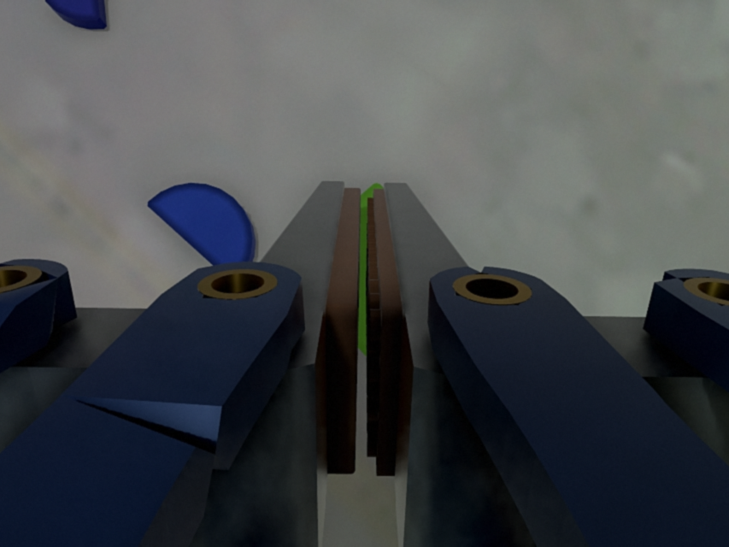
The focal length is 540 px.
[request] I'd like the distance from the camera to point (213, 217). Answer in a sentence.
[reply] It's about 11.0 centimeters away.
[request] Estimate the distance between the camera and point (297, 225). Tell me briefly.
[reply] About 7.3 centimeters from the camera.
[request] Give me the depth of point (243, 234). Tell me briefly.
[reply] Looks like 10.9 centimeters.
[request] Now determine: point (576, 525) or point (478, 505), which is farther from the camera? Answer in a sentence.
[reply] My answer is point (478, 505).
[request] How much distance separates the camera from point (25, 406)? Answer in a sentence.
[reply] It's about 4.0 centimeters away.
